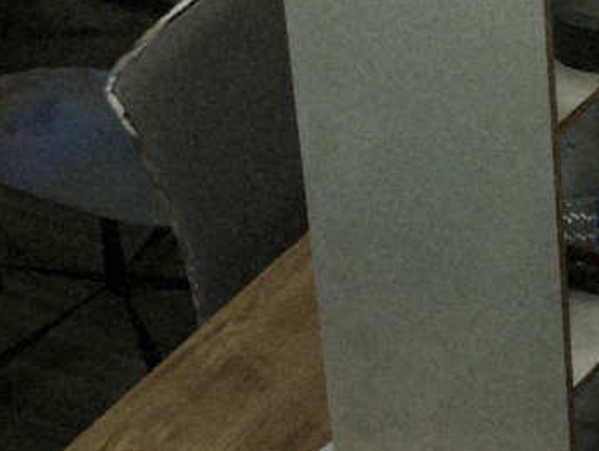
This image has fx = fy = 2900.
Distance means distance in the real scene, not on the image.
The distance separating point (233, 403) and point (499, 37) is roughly 0.88 m.
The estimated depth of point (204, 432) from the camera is 3.35 m.
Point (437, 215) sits 2.80 m from the camera.
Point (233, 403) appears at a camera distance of 3.39 m.
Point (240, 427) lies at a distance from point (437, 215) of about 0.63 m.
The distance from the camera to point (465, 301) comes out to 2.83 m.
